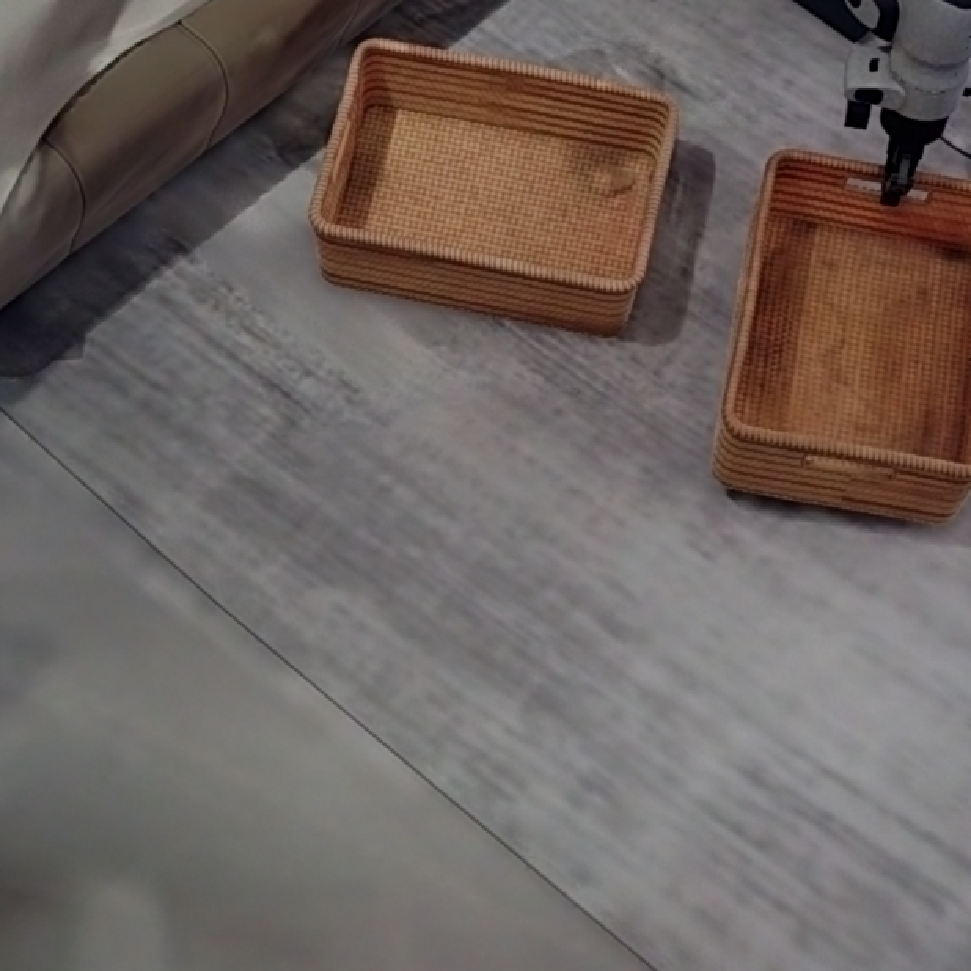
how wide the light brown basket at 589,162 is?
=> ~0.40 m
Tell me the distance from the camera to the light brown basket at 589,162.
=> ~3.13 m
